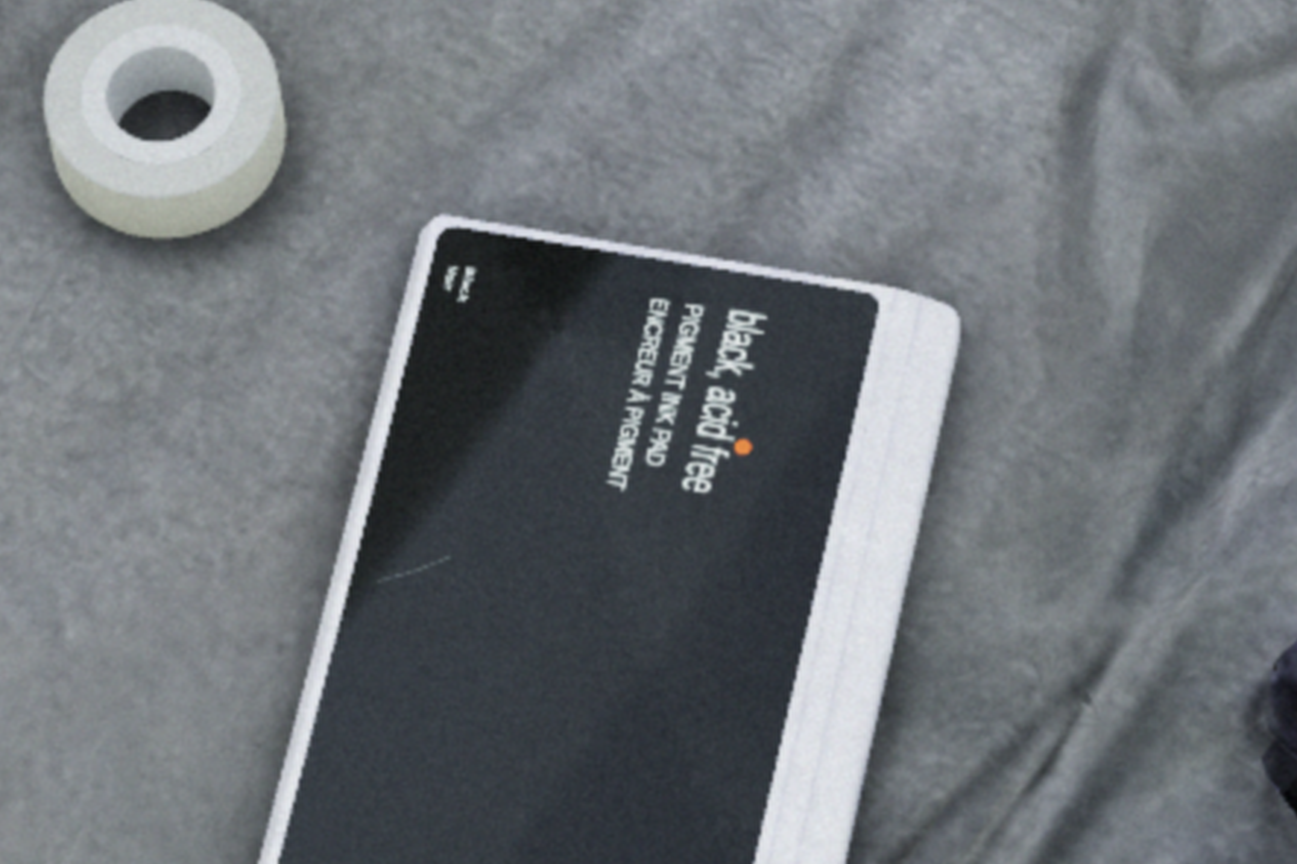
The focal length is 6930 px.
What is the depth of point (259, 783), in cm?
150.9
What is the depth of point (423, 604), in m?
1.51
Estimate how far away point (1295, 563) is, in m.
1.50
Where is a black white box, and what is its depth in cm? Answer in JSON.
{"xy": [578, 639], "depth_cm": 150.3}
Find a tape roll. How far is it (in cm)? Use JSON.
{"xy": [203, 36], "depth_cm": 157.3}
